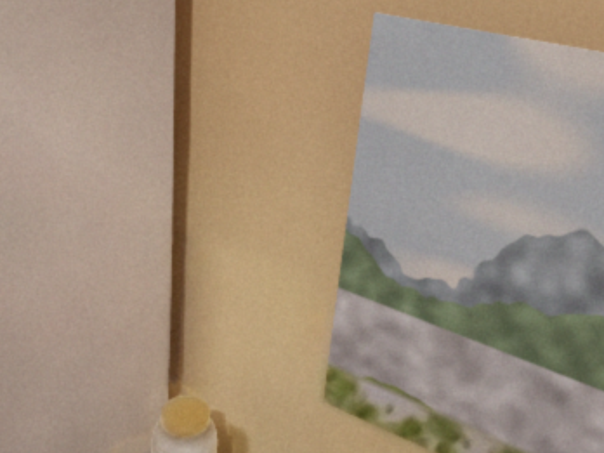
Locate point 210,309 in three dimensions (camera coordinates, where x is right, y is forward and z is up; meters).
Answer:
(-0.076, 0.564, -0.070)

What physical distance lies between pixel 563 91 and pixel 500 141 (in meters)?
0.04

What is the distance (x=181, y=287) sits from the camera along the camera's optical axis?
22.64 inches

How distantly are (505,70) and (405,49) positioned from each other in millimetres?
62

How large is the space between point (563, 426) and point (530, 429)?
0.073 ft

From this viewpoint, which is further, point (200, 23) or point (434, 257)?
point (200, 23)

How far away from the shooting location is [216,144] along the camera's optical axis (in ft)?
1.67

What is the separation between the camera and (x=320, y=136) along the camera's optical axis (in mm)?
457

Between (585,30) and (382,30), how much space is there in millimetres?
117

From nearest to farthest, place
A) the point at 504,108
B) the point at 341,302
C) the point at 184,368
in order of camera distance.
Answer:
the point at 504,108
the point at 341,302
the point at 184,368

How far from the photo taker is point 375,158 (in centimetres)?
43.6

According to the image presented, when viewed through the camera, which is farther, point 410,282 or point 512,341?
point 410,282

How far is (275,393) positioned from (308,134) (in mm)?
220

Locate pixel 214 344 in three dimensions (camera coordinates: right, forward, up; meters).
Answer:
(-0.074, 0.574, -0.101)

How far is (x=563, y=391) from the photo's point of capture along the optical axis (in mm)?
410

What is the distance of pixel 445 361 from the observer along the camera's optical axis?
45.1 centimetres

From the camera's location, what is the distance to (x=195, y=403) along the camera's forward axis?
0.49 meters

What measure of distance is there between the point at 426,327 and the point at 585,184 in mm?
144

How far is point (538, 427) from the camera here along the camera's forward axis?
0.43 meters

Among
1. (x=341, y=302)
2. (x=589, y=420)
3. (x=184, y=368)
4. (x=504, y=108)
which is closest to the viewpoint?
(x=504, y=108)

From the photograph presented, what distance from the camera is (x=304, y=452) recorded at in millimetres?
553

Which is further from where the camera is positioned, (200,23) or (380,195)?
(200,23)

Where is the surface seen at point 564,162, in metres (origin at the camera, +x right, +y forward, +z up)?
(0.147, 0.371, 0.036)
